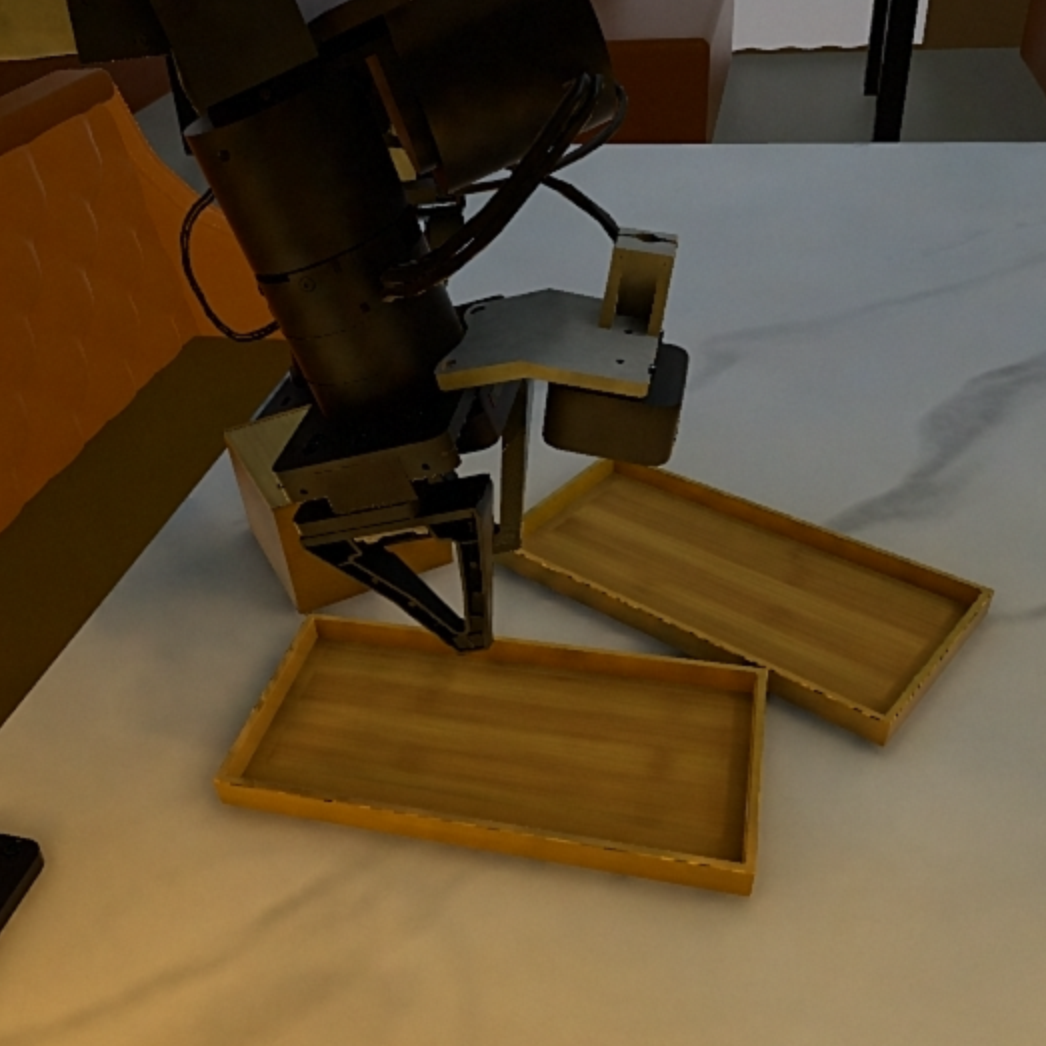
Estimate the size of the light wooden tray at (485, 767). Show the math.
True span ≈ 28.1 cm
Edges: (260, 700), (761, 783)
Span in the image = √((761 − 260)² + (783 − 700)²) = 508 px
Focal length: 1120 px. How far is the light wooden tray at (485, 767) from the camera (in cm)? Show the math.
Distance from the camera = focal length × true span ÷ span in the image = 1120 × 28.1 ÷ 508 = 62.0 cm
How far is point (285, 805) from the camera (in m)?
0.587
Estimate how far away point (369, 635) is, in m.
0.692
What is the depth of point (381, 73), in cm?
34.0
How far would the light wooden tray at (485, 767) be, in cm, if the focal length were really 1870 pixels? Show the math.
Distance from the camera = focal length × true span ÷ span in the image = 1870 × 28.1 ÷ 508 = 103.4 cm
